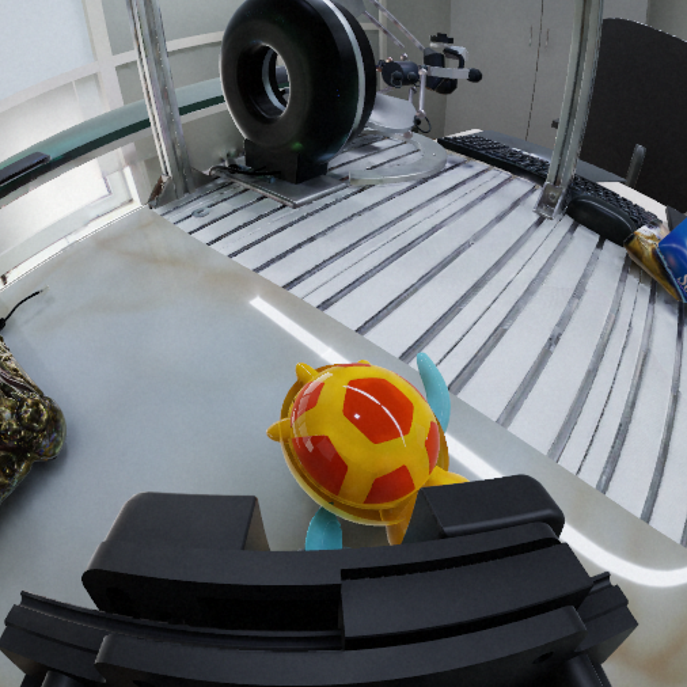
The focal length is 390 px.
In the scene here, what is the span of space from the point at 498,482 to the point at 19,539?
26.5 cm

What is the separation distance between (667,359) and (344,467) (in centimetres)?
32.1

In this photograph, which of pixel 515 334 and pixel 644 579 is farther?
pixel 515 334

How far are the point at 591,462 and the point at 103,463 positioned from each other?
0.308 meters

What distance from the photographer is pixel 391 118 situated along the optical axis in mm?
433

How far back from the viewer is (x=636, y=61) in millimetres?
649

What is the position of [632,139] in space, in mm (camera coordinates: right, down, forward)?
(878, -608, 824)

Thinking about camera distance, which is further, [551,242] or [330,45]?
[551,242]

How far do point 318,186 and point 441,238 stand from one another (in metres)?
0.169

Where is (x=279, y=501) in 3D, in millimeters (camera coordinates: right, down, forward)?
(-33, 84, 192)

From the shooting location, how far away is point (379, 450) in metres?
0.132

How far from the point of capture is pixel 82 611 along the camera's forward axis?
0.031m

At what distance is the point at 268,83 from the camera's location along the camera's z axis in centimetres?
43.7

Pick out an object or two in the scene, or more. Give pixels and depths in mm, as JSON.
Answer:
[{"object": "toy turtle", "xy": [348, 444], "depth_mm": 133}, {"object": "keyboard", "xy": [530, 167], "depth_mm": 497}, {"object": "black smartphone", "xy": [41, 158], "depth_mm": 754}]

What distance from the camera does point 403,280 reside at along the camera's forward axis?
325 millimetres

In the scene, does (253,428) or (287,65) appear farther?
(287,65)

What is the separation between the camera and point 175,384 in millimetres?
246

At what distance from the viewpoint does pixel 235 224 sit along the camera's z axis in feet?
1.308
